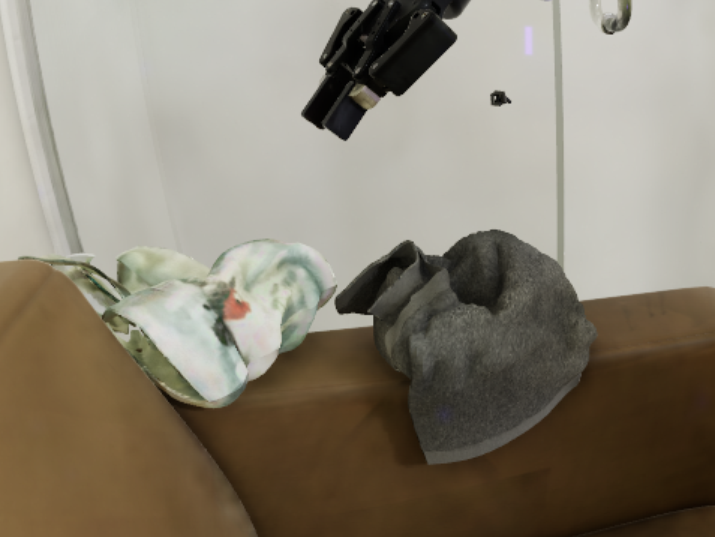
Between the dark gray cloth at pixel (520, 357) and the surface at (517, 461), the nearer to the camera turns out to be the dark gray cloth at pixel (520, 357).
Between the surface at (206, 489) and the surface at (594, 503), the nearer to the camera turns out to be the surface at (206, 489).
Between the surface at (406, 83) and the surface at (411, 372), the nearer to the camera turns out to be the surface at (406, 83).
Between the surface at (432, 288) and the surface at (312, 443), the nearer to the camera turns out to be the surface at (432, 288).
The dark gray cloth at pixel (520, 357) and the surface at (206, 489) are 27.8 cm apart.
